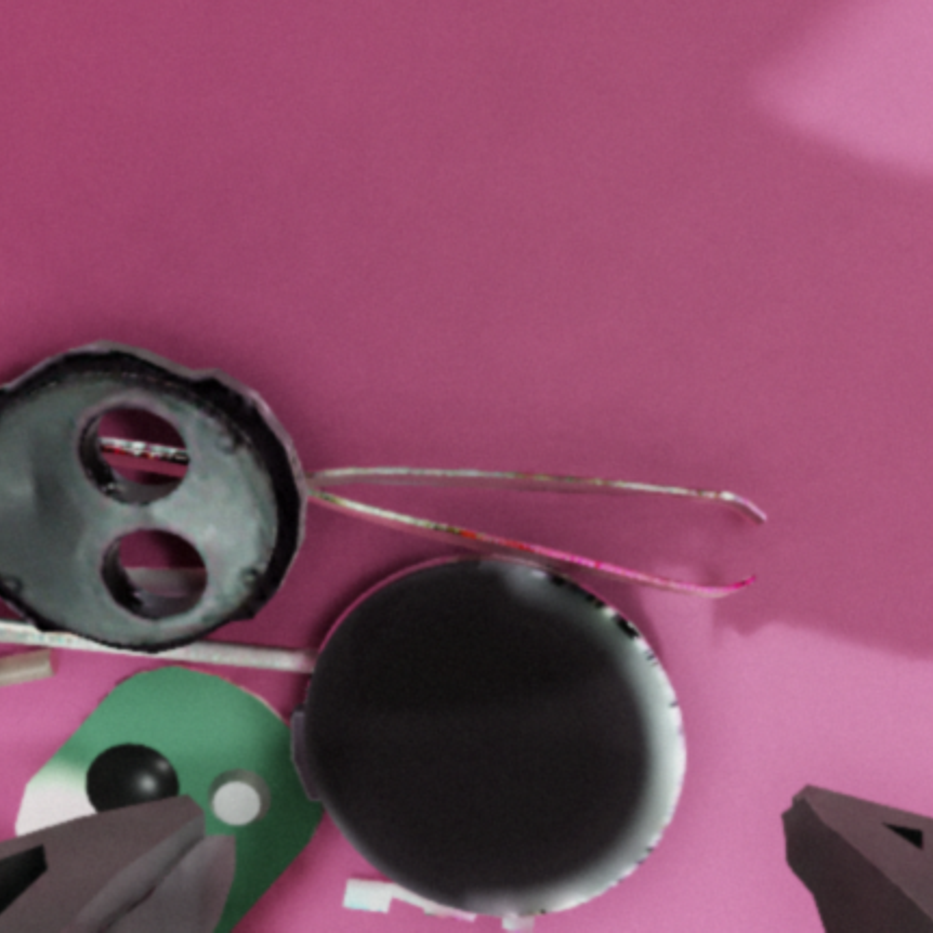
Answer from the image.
> In the wrist-mounted camera's picture, how far above or below the tool's aim does the tweezers located at column 490, row 481 appear?
Options: down by 2.7 centimetres | up by 2.7 centimetres
up by 2.7 centimetres
> Distance the end effector must still advance to come level with the black round watch glass located at column 546, row 724?
2.0 centimetres.
> How far must the end effector move forward until its tips are level with the tweezers located at column 490, row 481?
Options: 7.7 centimetres | 2.3 centimetres | 4.3 centimetres | 1.3 centimetres
2.3 centimetres
> In the gripper's frame, where vertically is pixel column 286, row 453 compared with the gripper's line of pointing?
Options: down by 3.1 centimetres | up by 3.1 centimetres
up by 3.1 centimetres
> Which of pixel column 602, row 555 or pixel column 895, row 193 is nearest the gripper's fingertips?
Options: pixel column 602, row 555 | pixel column 895, row 193
pixel column 602, row 555
